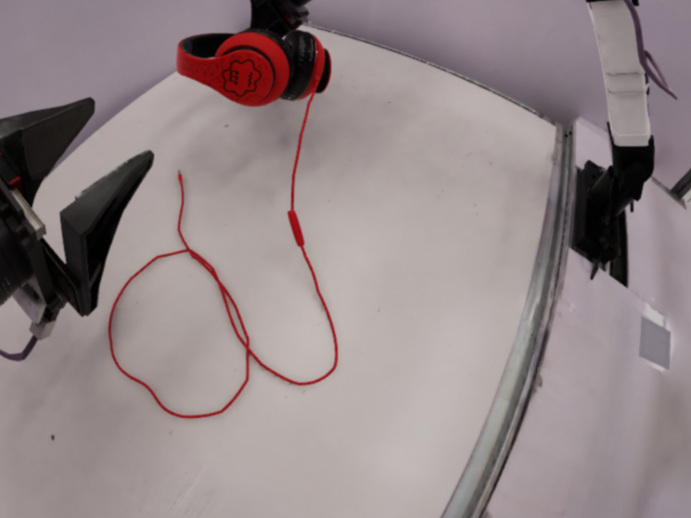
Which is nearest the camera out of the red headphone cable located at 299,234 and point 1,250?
I'd say point 1,250.
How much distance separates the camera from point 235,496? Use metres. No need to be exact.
Roughly 0.26 m from the viewpoint.
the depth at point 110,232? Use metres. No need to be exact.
Looks like 0.20 m.
